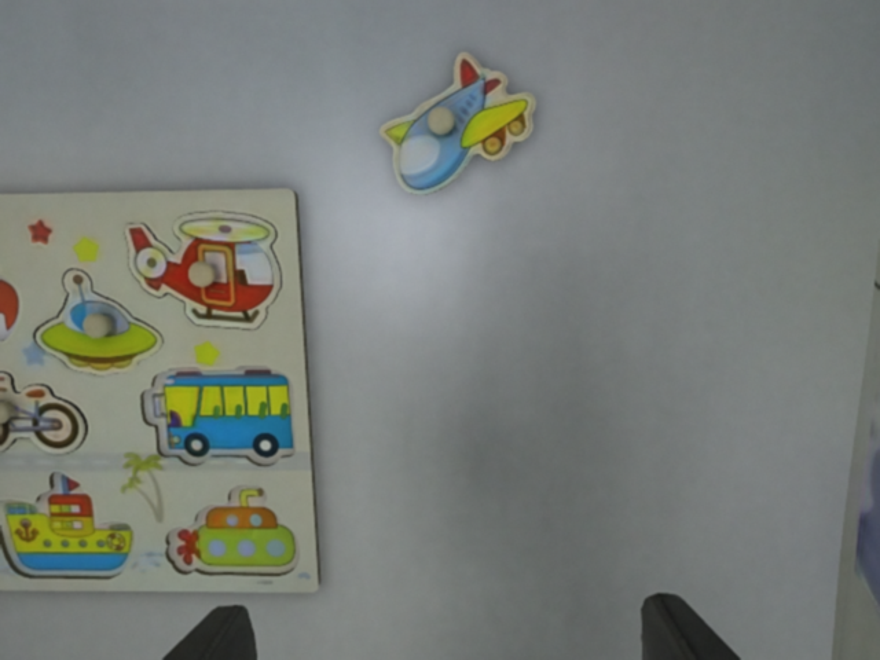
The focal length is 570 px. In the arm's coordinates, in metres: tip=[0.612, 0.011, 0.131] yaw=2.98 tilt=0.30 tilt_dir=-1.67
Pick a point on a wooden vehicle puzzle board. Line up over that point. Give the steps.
Wooden vehicle puzzle board: pixel (164, 495)
Spot straight below the gripper: (455, 359)
Error right in the image ≈ -0.164 m
Error up in the image ≈ -0.073 m
Image right, in the arm's axes = (cos(yaw), sin(yaw)) = (cos(2.98), sin(2.98)) = (-0.987, 0.161)
Image up, in the arm's axes = (-sin(yaw), cos(yaw)) = (-0.161, -0.987)
Move = error right * image right + error up * image up = -0.164 * (-0.987, 0.161) + (-0.073) * (-0.161, -0.987) = (0.174, 0.046) m
New position = tip + move = (0.612, 0.011) + (0.174, 0.046) = (0.786, 0.057) m
Length of the move = sqrt(0.174^2 + 0.046^2) = 0.180 m
Lined up to begin with (within 0.02 m)? 0.180 >= 0.02, so no
